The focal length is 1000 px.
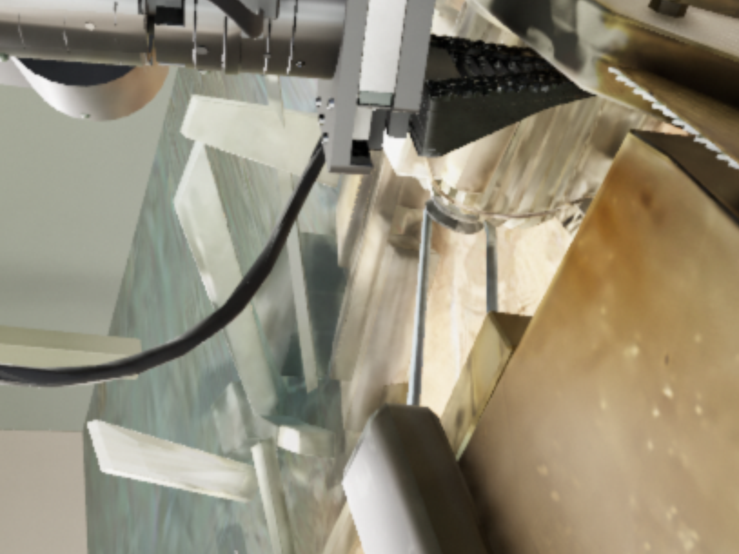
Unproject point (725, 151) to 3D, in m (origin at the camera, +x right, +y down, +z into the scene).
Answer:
(0.085, -0.030, 0.237)

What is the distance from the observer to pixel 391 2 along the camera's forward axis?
0.282 meters

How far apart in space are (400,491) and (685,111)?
0.150 metres

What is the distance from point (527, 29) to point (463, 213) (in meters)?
1.111

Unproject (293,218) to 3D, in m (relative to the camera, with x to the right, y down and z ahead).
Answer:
(-0.029, -0.022, 0.382)

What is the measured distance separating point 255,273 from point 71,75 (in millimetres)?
90

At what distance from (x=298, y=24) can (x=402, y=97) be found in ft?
0.121

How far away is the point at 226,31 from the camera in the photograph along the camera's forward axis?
0.287 metres

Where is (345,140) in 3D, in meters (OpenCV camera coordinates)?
(-0.007, -0.041, 0.303)

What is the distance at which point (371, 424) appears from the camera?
34.7 cm

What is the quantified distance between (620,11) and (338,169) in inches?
3.77

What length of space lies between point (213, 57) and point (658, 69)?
0.425ft

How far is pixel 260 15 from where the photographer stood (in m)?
0.273

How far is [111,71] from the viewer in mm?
339

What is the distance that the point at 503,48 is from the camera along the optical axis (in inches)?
13.48

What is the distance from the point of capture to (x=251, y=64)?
30.1 cm

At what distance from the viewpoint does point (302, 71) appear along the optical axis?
305 mm

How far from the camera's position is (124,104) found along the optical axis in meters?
0.376
